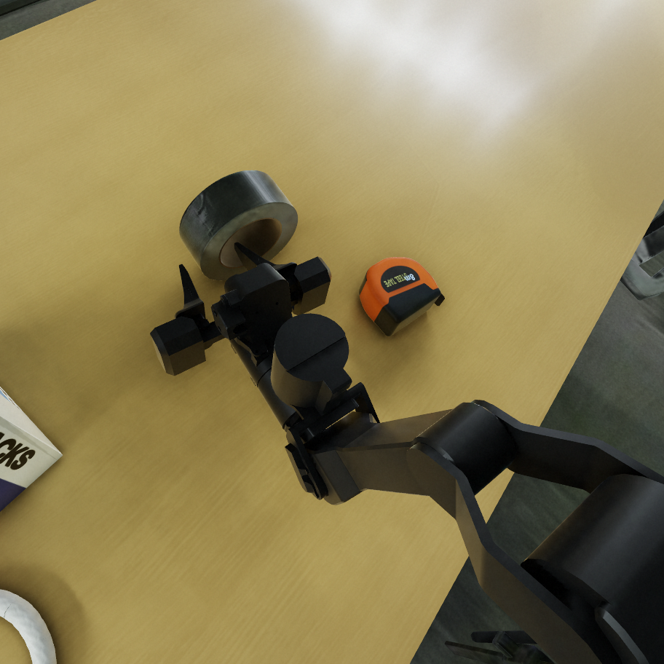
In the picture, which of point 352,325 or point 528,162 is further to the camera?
point 528,162

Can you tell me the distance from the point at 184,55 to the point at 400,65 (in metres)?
0.36

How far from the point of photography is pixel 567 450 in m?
0.25

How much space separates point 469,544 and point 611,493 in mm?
65

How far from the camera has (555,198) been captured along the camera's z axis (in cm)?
75.9

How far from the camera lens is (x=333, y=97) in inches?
30.13

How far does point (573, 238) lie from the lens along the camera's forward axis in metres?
0.73

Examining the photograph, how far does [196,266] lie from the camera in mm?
586

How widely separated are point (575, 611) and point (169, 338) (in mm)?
353

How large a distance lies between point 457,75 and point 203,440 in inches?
29.26

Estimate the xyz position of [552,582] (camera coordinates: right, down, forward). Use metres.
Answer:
(0.087, 0.099, 0.204)

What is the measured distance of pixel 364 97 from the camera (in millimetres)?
780

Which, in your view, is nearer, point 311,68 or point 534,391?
point 534,391

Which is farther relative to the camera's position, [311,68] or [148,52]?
[311,68]

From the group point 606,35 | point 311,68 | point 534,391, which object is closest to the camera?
point 534,391

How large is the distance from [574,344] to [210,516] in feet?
1.59

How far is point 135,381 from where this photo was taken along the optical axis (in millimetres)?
512

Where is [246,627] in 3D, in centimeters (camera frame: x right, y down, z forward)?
(-7.6, 25.8, 44.0)

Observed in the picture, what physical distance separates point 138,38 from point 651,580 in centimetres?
88.4

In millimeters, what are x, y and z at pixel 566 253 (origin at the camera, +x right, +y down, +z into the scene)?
(332, -113, 713)

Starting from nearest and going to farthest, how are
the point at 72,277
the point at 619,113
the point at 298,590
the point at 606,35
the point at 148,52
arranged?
the point at 298,590
the point at 72,277
the point at 148,52
the point at 619,113
the point at 606,35

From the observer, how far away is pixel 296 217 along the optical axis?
0.55m

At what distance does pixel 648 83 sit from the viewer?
950 mm
